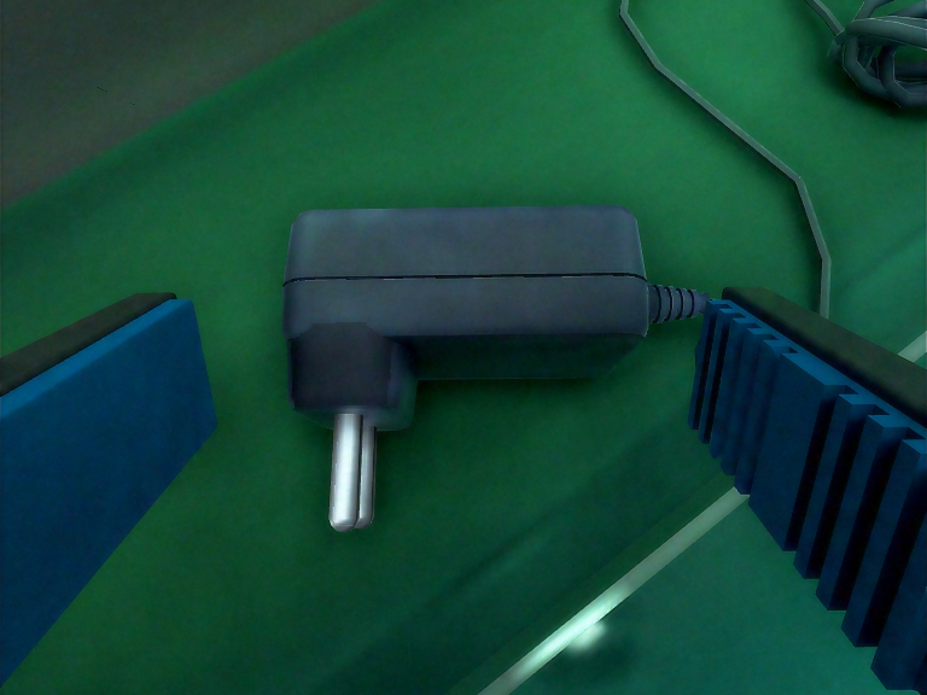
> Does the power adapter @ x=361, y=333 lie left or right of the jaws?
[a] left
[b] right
[a] left
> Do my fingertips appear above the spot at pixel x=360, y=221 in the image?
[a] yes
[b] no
[b] no
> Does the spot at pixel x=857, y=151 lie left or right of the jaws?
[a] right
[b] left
[a] right
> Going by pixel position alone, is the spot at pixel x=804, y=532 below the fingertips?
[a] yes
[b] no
[a] yes
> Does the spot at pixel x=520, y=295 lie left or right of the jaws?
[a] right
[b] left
[a] right
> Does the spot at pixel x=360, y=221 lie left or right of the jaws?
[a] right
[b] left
[b] left
